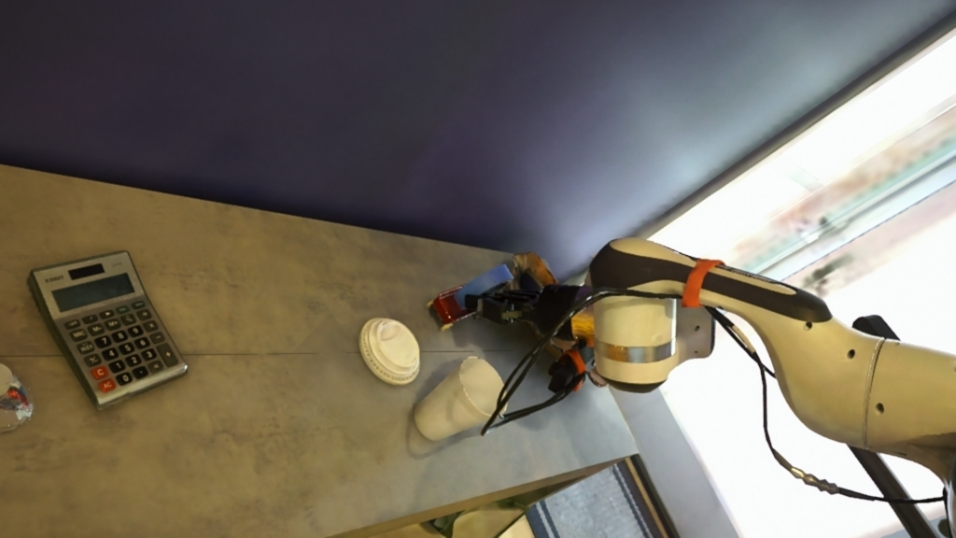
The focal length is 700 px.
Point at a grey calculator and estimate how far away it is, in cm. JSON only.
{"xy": [117, 354], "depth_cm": 67.9}
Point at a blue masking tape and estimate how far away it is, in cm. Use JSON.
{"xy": [499, 276], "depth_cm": 104.3}
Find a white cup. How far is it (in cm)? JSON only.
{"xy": [470, 389], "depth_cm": 96.9}
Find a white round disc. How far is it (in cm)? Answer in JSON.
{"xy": [371, 362], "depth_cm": 93.5}
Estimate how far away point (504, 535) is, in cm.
206.6
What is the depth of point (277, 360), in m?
0.84
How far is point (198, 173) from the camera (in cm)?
87.6
